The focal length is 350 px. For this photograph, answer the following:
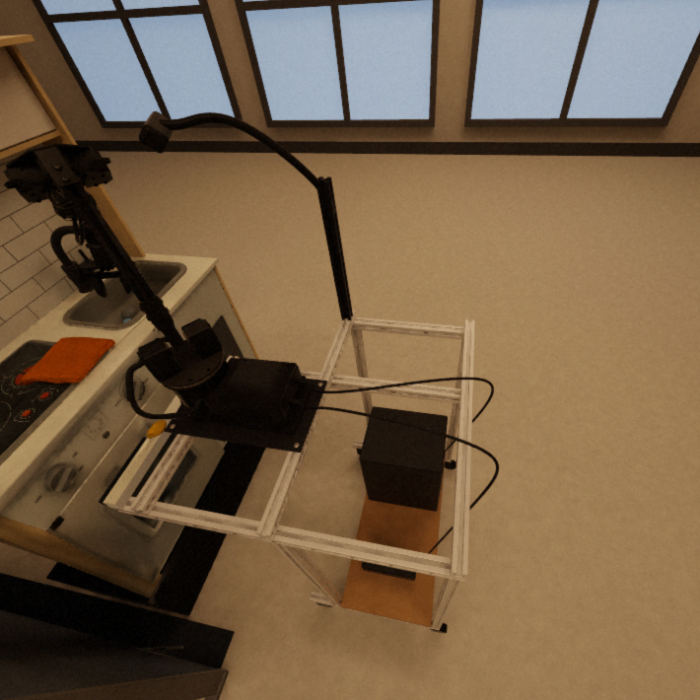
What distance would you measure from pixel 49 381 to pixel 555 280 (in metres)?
1.98

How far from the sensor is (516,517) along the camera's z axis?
3.340ft

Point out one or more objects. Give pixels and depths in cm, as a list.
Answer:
- orange folded cloth (74, 357): 71.4 cm

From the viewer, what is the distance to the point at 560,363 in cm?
138.1

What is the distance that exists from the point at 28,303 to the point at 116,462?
0.39 metres

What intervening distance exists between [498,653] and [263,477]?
0.83m

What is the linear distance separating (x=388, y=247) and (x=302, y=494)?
1.53 metres

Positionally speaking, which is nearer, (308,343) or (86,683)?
(86,683)

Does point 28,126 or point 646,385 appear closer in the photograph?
point 28,126

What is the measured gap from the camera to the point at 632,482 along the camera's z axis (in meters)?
1.02

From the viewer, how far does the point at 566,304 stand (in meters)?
1.61

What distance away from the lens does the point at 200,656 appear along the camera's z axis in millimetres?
922

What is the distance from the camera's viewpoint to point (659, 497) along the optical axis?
3.223 feet

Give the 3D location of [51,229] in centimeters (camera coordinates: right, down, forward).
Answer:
(-62.4, -26.1, 84.7)

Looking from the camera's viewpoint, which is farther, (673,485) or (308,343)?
(308,343)

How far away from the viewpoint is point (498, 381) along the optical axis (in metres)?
1.37

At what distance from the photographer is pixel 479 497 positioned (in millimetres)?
502

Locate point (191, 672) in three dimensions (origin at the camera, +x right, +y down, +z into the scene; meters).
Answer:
(-0.323, 0.690, 0.798)
